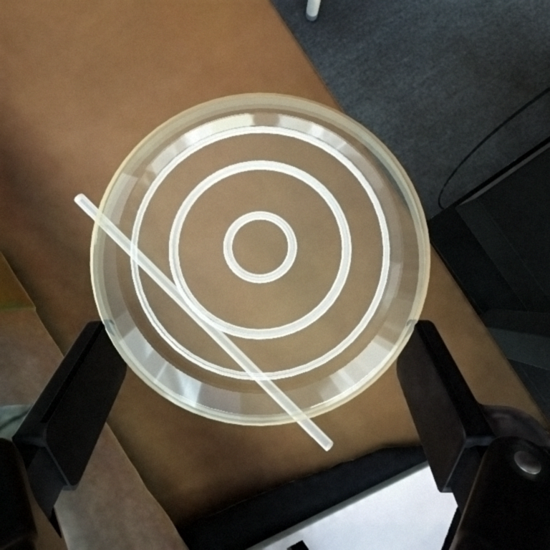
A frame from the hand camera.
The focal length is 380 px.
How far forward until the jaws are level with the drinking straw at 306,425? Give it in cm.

roughly 3.1 centimeters

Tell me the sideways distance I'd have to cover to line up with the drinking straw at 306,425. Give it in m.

right by 0.021 meters

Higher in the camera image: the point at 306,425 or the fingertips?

the fingertips

